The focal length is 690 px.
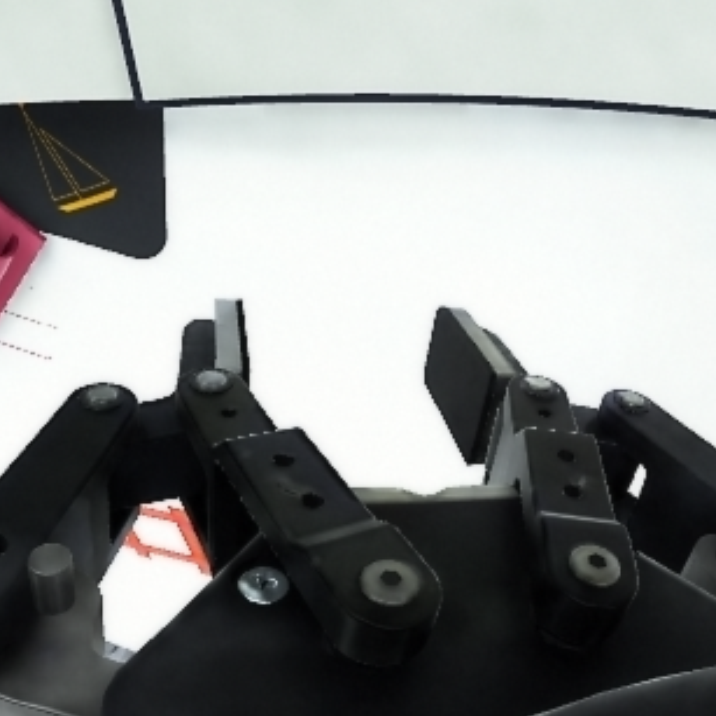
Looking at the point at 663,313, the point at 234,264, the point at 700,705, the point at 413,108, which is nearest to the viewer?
the point at 700,705

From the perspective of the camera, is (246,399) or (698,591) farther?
(246,399)

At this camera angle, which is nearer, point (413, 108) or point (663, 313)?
point (413, 108)

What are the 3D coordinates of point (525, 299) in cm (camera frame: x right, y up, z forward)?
(7.2, 2.4, 28.6)

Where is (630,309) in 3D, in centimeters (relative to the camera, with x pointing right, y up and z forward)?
(11.6, 1.8, 27.7)

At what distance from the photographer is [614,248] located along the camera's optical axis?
0.847 ft

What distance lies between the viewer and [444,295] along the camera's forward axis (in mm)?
295

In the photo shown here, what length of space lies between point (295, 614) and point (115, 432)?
0.042 metres

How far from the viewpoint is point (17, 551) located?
7.3cm

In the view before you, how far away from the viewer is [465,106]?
0.759 feet

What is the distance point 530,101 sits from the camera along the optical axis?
18.9 cm

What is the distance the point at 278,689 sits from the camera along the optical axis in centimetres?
6.6

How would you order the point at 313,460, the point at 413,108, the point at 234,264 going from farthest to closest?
the point at 234,264, the point at 413,108, the point at 313,460

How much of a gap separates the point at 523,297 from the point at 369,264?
0.221 feet

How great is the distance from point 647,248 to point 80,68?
21.8 centimetres

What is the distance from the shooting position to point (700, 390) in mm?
298

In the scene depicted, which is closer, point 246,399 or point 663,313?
point 246,399

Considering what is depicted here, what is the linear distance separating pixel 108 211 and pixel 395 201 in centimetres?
13.6

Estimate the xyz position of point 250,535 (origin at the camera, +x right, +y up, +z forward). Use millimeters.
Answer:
(-16, -28, 104)

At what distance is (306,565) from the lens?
0.240 ft

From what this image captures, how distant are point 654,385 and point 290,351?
17.8 centimetres

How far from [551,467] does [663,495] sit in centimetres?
3.3

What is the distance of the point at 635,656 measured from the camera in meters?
0.074
